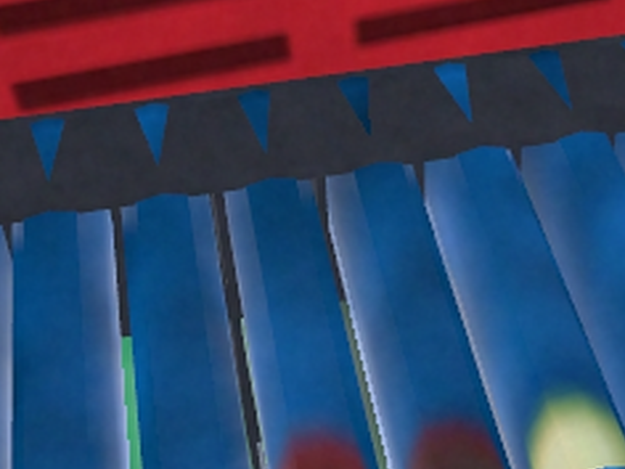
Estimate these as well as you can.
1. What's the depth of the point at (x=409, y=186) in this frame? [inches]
6.6 inches.
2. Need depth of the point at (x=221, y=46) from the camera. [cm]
18.0 centimeters.
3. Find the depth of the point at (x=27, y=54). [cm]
17.6 centimeters.
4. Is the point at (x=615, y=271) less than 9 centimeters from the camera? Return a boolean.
False
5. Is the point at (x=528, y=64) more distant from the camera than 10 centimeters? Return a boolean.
True
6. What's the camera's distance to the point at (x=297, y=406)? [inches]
5.6 inches.
